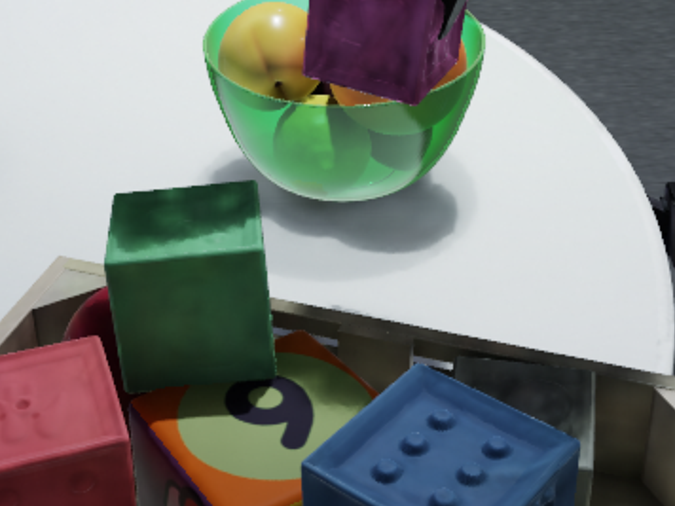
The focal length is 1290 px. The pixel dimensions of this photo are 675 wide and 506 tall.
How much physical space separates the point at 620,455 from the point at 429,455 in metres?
0.188

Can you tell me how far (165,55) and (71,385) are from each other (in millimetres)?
472

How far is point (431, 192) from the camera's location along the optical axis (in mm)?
706

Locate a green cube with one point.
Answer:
(156, 260)

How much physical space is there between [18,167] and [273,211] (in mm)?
157

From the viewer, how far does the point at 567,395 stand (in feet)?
1.591

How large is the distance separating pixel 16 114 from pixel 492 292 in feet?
1.089

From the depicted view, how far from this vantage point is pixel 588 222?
0.679 m

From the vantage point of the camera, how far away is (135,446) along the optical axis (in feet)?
1.498

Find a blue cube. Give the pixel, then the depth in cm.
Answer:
(454, 501), 33.7 cm

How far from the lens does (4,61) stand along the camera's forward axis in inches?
33.38

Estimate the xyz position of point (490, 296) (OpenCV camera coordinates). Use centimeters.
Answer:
(7.3, 2.1, 62.8)

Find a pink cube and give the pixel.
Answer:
[383, 2]

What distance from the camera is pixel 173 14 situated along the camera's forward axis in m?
0.905

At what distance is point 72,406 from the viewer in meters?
0.405

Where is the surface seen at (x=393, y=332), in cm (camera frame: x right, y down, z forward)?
(2.2, 3.2, 52.2)

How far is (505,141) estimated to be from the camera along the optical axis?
2.461ft
